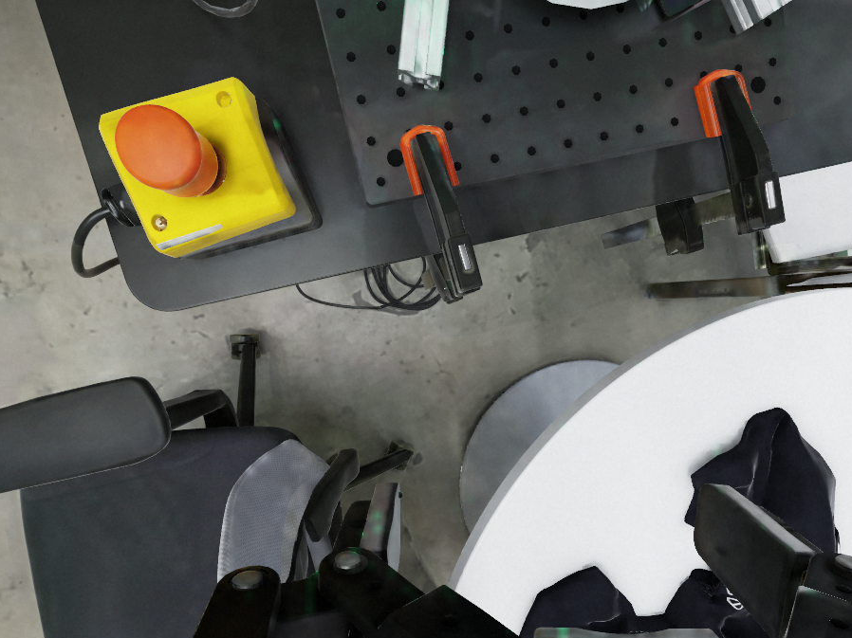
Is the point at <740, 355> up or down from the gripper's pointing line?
down
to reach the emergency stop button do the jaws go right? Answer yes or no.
no
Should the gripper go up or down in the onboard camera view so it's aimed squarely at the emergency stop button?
up
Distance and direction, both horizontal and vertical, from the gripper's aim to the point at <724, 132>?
right: 15.9 centimetres, up: 15.1 centimetres
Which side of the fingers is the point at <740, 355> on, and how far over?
right: 26.5 centimetres
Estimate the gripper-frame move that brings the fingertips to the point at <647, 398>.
right: 17.2 centimetres, down: 6.5 centimetres, forward: 33.7 centimetres
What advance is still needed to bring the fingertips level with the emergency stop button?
about 10.3 centimetres
